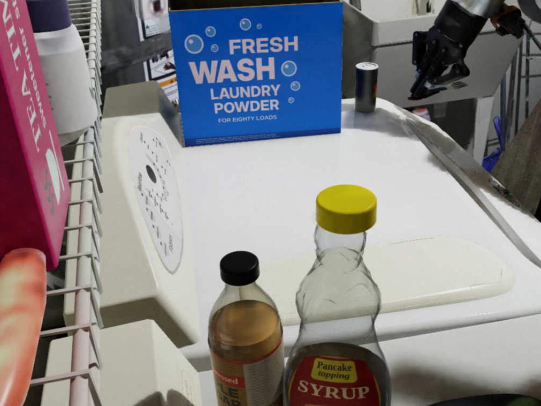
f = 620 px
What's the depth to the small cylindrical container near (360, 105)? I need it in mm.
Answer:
approx. 1188 millimetres
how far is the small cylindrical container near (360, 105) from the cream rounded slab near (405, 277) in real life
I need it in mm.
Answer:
approx. 531 millimetres
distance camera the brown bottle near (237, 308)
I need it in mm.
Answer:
approx. 494 millimetres
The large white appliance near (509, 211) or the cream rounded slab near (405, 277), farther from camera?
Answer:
the large white appliance
